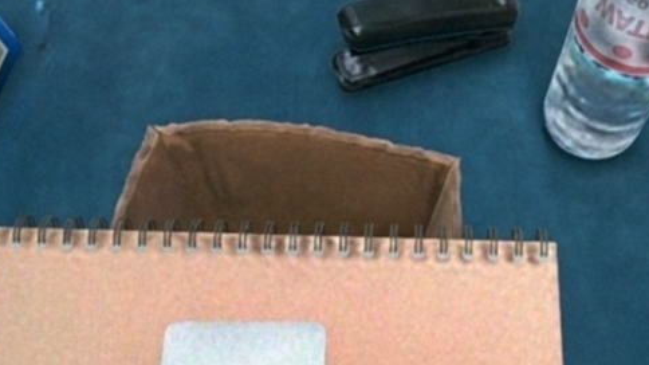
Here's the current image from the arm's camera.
So which is further, the surface at (604, 156) or the surface at (233, 156)?
The surface at (604, 156).
Say the depth of the black stapler @ (447, 16). Give it in centimeters. Round it.
44 cm.
How far from the camera would you say the surface at (475, 219) is? Give it in centimeters. Round it.
44 cm.
